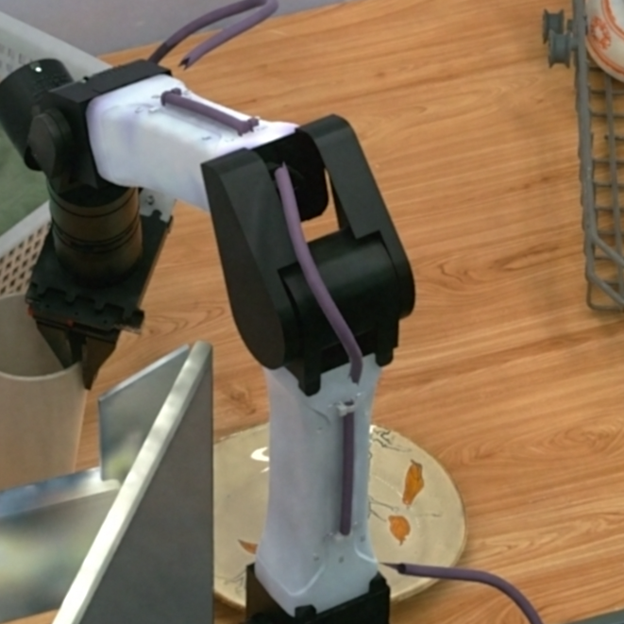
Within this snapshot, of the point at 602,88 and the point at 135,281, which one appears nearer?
the point at 135,281

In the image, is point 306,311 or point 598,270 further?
point 598,270

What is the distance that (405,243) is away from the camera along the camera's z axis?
3.160m

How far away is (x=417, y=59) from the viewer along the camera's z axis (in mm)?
3334

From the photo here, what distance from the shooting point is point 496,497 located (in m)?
2.949

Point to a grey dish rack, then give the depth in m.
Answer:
(578, 29), 3.204 m

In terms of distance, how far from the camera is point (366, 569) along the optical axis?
262.5cm

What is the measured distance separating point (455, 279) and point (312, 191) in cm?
62.6

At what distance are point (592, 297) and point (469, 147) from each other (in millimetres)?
195

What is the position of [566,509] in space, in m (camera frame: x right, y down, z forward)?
(0.174, 0.135, 2.940)

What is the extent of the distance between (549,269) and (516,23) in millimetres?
304

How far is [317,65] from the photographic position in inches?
130.93

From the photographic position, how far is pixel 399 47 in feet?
10.973

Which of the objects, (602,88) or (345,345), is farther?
(602,88)

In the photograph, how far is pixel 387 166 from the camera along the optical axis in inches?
127.15

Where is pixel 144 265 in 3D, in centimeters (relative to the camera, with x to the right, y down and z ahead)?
(-10.9, -3.0, 280.8)

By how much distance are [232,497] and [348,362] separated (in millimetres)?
441

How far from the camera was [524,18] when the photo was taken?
3376 millimetres
